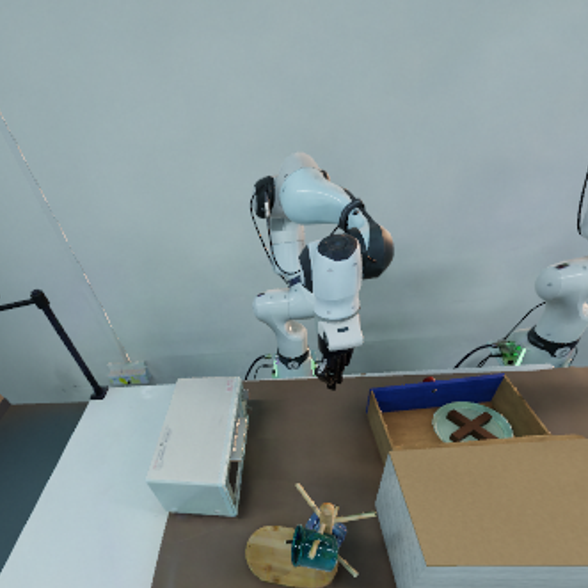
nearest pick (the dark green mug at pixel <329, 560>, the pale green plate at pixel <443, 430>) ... dark green mug
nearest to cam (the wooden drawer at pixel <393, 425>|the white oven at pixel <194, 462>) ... white oven
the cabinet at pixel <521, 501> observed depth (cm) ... 62
